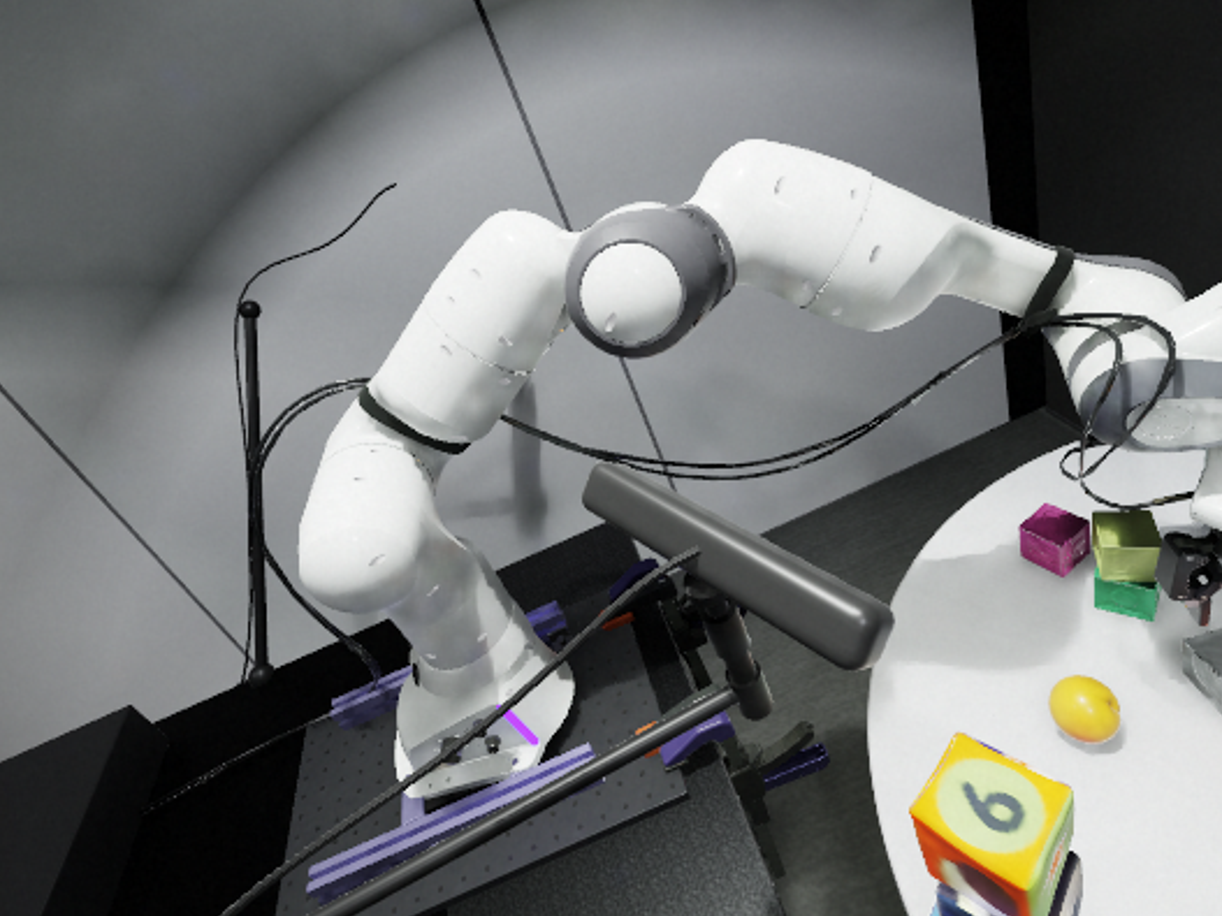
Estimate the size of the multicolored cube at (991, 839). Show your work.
Physical size ≈ 10.2 cm
Opposite edges: (962, 892), (1033, 767)
Size in pixels = sqrt((1033 - 962)^2 + (892 - 767)^2) = 144 px
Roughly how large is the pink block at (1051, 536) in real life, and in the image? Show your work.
Physical size ≈ 8.4 cm
Opposite edges: (1022, 522), (1087, 554)
Size in pixels = sqrt((1087 - 1022)^2 + (554 - 522)^2) = 72 px
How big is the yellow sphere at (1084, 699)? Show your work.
Physical size ≈ 6.0 cm
Opposite edges: (1084, 675), (1084, 741)
Size in pixels = 741 - 675 = 66 px
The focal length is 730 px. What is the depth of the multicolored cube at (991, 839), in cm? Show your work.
Depth = focal length * physical size / size in pixels = 730 * 10.2 / 144 = 51.7 cm
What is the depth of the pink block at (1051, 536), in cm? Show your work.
Depth = focal length * physical size / size in pixels = 730 * 8.4 / 72 = 85.2 cm
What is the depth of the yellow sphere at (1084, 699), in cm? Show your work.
Depth = focal length * physical size / size in pixels = 730 * 6.0 / 66 = 66.4 cm
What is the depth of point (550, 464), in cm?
186.1
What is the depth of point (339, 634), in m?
0.831
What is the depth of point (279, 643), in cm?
193.6
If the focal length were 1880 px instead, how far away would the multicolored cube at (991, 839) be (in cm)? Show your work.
Depth = focal length * physical size / size in pixels = 1880 * 10.2 / 144 = 133.2 cm
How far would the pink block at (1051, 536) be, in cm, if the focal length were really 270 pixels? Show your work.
Depth = focal length * physical size / size in pixels = 270 * 8.4 / 72 = 31.5 cm
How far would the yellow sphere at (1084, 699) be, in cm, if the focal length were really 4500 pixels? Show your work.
Depth = focal length * physical size / size in pixels = 4500 * 6.0 / 66 = 409.1 cm
